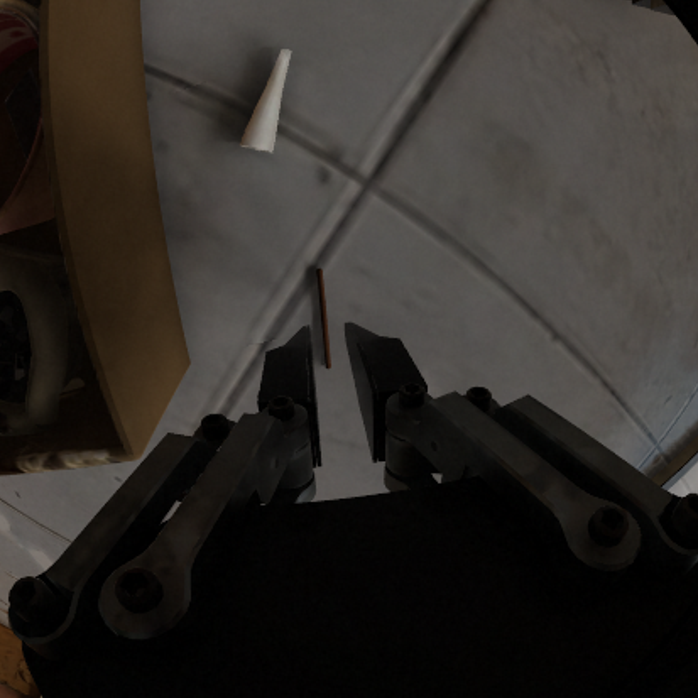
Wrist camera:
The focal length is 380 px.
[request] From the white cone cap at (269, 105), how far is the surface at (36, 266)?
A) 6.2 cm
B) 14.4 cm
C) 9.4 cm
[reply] C
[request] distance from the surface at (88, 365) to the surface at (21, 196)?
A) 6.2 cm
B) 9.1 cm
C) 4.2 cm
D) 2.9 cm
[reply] B
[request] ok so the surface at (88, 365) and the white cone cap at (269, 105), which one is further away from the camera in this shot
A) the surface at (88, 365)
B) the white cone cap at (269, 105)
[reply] A
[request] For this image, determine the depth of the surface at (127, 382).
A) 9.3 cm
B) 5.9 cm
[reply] A
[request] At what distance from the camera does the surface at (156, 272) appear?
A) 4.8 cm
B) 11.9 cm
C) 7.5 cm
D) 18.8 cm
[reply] B
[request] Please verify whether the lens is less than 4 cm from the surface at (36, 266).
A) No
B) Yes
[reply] A
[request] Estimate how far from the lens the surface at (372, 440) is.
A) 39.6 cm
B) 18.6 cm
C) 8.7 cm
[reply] C
